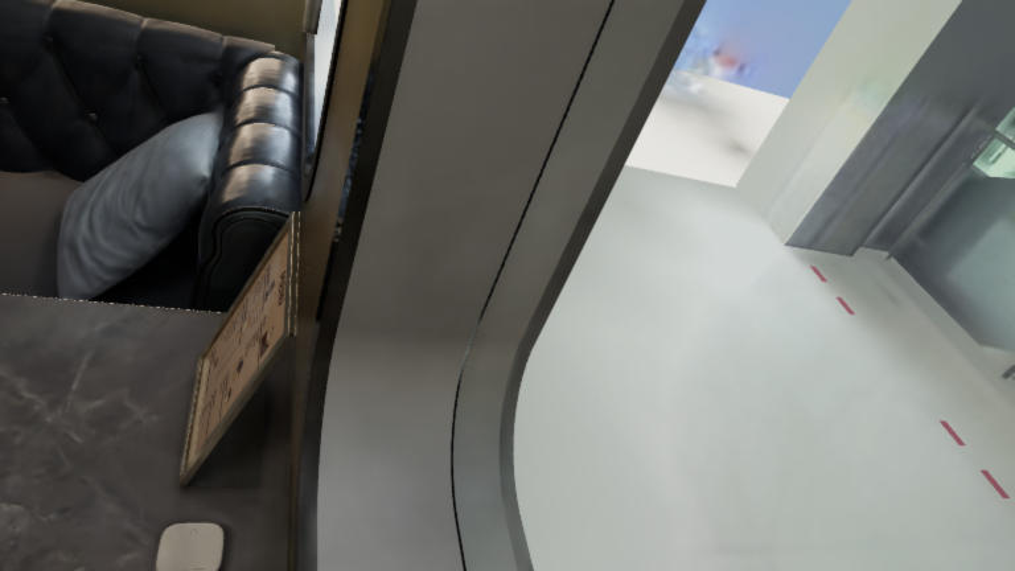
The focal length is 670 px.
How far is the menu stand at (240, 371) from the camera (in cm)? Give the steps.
Physical size ≈ 32.5 cm
Edges: (212, 487), (274, 239)
Size in the image = √((274 − 212)² + (487 − 239)²) = 256 px
Depth = focal length × physical size / size in the image = 670 × 32.5 / 256 = 85.1 cm
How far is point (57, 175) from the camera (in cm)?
162.0
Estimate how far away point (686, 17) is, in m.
0.585
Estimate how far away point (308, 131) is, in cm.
132.4
